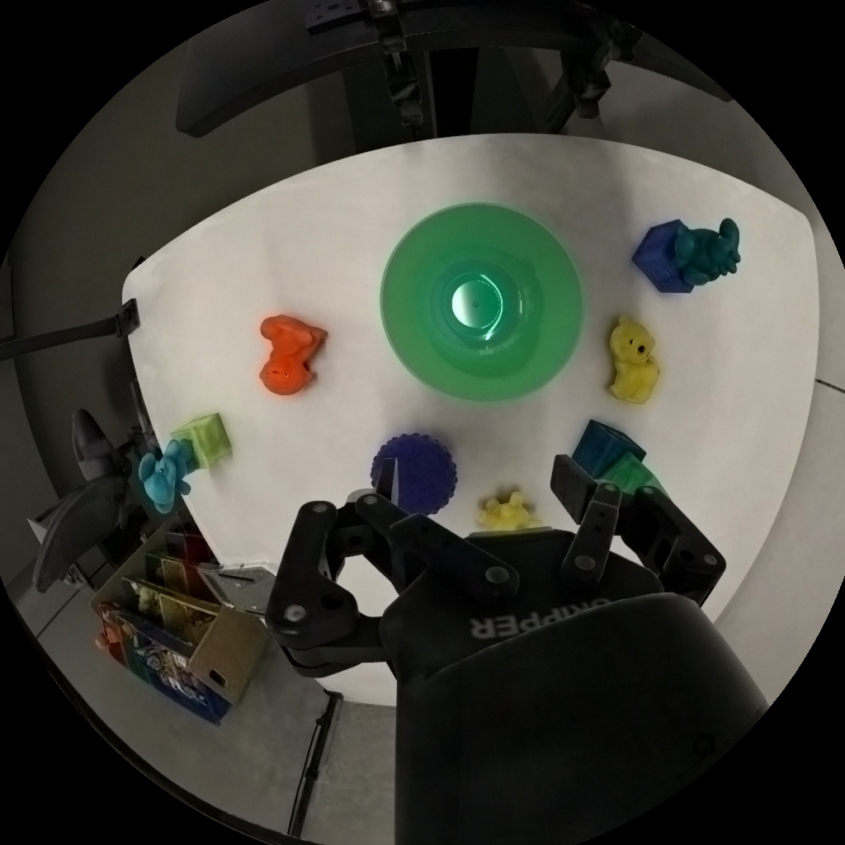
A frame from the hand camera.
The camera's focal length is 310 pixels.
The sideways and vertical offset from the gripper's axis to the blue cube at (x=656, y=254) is 190 millimeters to the right and 159 millimeters up.
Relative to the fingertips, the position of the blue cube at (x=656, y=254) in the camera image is higher.
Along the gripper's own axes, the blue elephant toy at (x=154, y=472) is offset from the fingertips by 314 millimeters to the left, 52 millimeters down and 64 millimeters forward.
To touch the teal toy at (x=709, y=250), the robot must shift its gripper 208 millimeters to the right, 163 millimeters up and 26 millimeters forward.
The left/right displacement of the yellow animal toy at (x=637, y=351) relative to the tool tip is 180 millimeters to the right.
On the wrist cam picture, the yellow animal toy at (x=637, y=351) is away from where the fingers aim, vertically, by 63 millimeters up.
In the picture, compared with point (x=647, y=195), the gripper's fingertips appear lower.
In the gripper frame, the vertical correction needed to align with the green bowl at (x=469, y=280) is 116 millimeters up.
